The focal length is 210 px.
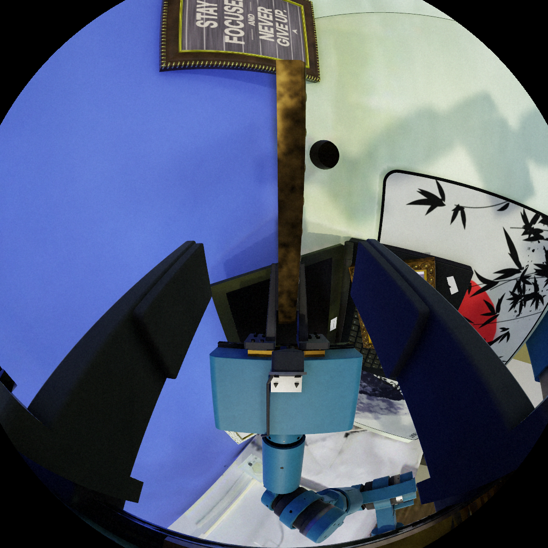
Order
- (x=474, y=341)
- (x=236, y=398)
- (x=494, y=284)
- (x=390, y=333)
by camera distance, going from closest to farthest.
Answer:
1. (x=474, y=341)
2. (x=390, y=333)
3. (x=236, y=398)
4. (x=494, y=284)

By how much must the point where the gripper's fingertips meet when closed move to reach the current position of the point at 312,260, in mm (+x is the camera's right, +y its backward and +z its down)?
(58, -254, -19)

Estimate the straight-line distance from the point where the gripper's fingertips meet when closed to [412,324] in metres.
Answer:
0.049

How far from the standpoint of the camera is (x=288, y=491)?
16.1 centimetres

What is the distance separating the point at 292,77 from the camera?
0.239 ft

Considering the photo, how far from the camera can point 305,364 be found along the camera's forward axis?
6.79 inches

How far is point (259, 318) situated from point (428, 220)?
1.042 ft

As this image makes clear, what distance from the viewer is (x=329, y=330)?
44.3 cm

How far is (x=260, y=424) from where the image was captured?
0.556 ft

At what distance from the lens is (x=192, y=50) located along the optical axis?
137mm

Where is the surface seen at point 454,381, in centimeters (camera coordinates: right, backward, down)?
(3.1, -2.4, 1.9)

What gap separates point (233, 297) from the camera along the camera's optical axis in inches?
11.76

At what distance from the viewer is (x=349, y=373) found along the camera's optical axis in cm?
17.0

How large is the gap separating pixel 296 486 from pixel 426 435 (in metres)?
0.265

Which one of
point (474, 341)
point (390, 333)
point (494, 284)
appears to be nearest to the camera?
point (474, 341)

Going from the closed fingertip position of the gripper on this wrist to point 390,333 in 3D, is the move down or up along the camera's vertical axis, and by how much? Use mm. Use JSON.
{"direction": "down", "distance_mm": 16}

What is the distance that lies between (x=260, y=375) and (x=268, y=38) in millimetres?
419

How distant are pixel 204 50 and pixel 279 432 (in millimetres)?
426

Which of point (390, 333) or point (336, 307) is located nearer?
point (390, 333)

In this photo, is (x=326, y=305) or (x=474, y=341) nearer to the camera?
(x=474, y=341)

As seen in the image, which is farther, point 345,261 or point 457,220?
point 345,261

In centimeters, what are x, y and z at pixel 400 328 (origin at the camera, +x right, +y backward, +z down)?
(2.9, -4.2, 1.2)

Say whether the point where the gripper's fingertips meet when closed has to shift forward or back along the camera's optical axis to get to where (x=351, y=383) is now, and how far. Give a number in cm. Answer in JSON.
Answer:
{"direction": "forward", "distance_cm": 9.3}

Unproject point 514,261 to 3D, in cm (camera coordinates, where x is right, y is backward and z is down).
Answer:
(39.9, -19.3, -2.1)

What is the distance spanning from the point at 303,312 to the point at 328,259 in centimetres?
17.9

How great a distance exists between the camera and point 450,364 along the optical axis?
26mm

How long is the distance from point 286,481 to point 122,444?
0.248 m
